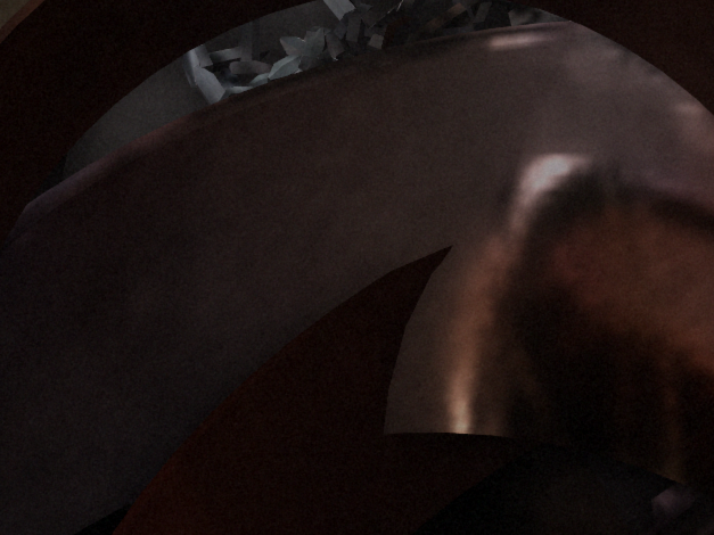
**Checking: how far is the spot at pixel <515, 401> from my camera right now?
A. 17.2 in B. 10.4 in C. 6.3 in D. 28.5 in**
C. 6.3 in

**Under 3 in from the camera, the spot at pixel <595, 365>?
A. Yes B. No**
B. No

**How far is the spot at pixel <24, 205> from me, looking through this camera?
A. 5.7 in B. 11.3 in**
A. 5.7 in

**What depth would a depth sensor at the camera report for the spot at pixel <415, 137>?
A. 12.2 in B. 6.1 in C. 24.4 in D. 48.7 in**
B. 6.1 in

